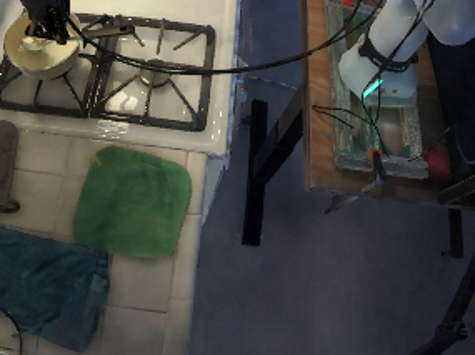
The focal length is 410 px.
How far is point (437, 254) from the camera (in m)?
1.719
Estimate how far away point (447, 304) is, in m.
1.637
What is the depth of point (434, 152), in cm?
92.2
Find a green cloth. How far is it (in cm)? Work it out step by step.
Pixel: (130, 187)
Opposite edges: (81, 189), (184, 219)
Apparent size = sqrt((184 - 81)^2 + (219 - 189)^2) = 107 px
Physical size ≈ 19.6 cm
Distance = focal length * physical size / apparent size = 410 * 19.6 / 107 = 75.1 cm
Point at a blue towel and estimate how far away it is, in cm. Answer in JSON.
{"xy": [30, 287], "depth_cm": 65.4}
